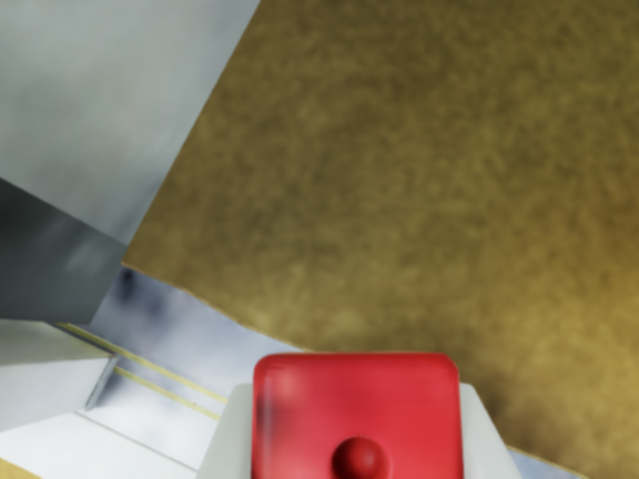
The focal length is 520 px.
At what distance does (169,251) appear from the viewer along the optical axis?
0.149 metres

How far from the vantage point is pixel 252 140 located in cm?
15.6

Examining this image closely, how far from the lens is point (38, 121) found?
9.2cm

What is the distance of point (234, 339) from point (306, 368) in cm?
6.5

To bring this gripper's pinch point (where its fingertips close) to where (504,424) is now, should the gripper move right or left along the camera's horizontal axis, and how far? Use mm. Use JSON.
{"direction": "right", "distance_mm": 44}

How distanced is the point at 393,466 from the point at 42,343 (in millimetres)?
86

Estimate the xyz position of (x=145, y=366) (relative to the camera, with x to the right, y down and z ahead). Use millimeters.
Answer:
(-48, 35, 144)

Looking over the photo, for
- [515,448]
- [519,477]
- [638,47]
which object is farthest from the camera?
[638,47]

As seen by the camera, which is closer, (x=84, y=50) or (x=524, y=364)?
(x=84, y=50)

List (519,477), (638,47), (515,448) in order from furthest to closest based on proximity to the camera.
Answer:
1. (638,47)
2. (515,448)
3. (519,477)

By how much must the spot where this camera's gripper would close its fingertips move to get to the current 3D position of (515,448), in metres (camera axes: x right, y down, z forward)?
(0.046, 0.021, 0.036)

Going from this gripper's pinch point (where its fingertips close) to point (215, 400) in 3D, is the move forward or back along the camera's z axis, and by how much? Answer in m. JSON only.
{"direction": "forward", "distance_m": 0.039}

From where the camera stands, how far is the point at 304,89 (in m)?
0.159

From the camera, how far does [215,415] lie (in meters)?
0.142

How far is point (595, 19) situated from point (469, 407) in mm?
137

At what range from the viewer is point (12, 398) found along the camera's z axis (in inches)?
3.98

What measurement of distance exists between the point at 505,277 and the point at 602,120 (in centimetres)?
5.9

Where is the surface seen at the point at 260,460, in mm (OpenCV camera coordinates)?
(-9, 35, 84)

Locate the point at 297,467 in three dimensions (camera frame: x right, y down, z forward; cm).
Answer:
(-0.3, 3.6, 8.3)

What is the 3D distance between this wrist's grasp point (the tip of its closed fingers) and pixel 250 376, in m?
0.048

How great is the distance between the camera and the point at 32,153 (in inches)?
3.70

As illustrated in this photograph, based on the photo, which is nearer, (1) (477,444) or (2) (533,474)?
(1) (477,444)

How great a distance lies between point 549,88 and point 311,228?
86 millimetres

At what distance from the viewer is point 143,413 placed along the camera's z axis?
0.469 feet

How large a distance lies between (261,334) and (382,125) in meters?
0.071

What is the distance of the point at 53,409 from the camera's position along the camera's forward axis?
0.395 feet

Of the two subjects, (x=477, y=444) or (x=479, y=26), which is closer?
(x=477, y=444)
